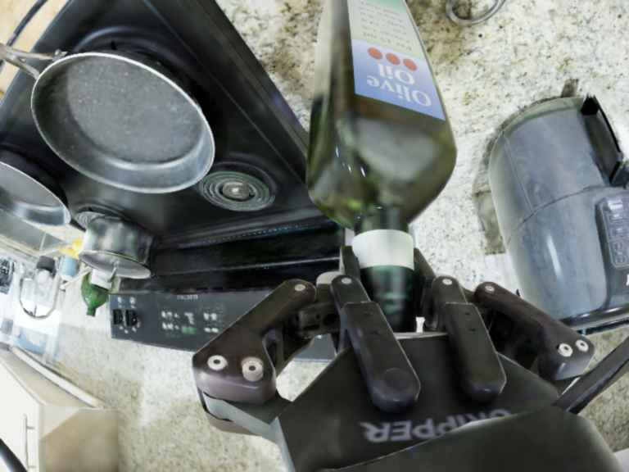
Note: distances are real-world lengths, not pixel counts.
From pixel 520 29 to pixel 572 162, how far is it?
0.180 meters

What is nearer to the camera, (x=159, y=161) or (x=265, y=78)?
(x=265, y=78)

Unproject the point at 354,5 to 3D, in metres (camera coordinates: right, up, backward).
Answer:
(0.030, 0.174, -0.190)

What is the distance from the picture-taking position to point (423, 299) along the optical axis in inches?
5.25

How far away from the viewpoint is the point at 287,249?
2.161ft

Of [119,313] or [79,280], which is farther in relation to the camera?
[79,280]

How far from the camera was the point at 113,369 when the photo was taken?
0.851m

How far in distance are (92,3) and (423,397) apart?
1.331 feet

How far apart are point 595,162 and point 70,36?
65.9cm

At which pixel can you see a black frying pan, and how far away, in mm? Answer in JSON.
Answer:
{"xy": [151, 112], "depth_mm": 352}

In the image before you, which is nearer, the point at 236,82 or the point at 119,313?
the point at 236,82

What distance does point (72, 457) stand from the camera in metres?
0.561

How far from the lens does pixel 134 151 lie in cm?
42.3

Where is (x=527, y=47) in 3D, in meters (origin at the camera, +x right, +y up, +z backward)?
(0.276, 0.244, -0.286)

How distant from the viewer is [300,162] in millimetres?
477

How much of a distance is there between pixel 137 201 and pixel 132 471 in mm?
837

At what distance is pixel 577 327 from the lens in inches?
11.25

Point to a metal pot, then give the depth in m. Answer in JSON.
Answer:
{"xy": [133, 233], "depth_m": 0.661}

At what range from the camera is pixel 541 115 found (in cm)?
33.9

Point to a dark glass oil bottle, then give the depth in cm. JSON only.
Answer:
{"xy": [373, 140], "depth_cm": 13.9}
